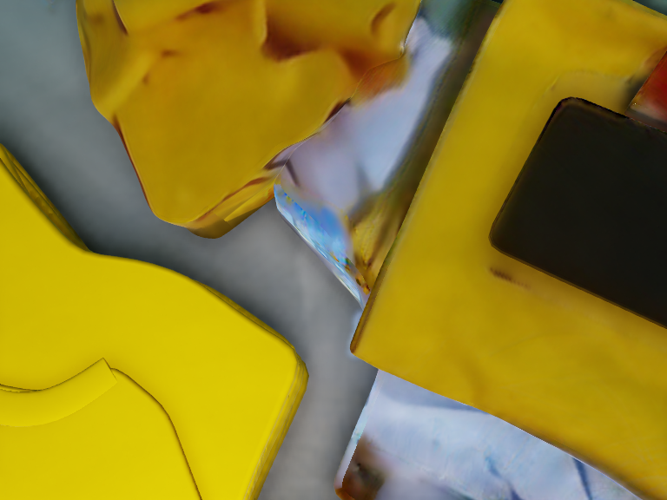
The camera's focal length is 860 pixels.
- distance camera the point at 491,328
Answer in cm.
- 32.8 centimeters
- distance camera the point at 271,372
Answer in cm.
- 37.5 centimeters
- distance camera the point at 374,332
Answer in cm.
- 33.7 centimeters
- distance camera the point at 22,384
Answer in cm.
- 38.2 centimeters
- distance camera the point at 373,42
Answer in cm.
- 38.7 centimeters
